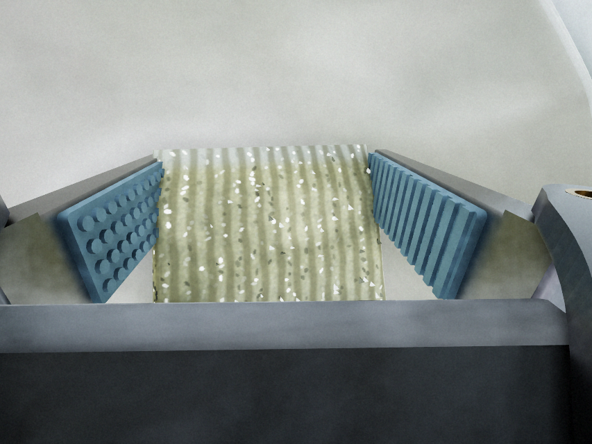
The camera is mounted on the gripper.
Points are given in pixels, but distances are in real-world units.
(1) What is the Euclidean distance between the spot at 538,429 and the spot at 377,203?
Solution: Around 8.3 cm, point to point.
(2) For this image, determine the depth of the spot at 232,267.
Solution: About 8.2 cm.
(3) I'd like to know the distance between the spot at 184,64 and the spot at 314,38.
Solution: Roughly 6.1 cm.
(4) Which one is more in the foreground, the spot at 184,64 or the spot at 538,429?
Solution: The spot at 538,429, by the look of it.
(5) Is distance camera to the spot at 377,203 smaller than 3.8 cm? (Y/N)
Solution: N.
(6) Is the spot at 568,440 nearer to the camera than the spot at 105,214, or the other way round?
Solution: The spot at 568,440 is in front.
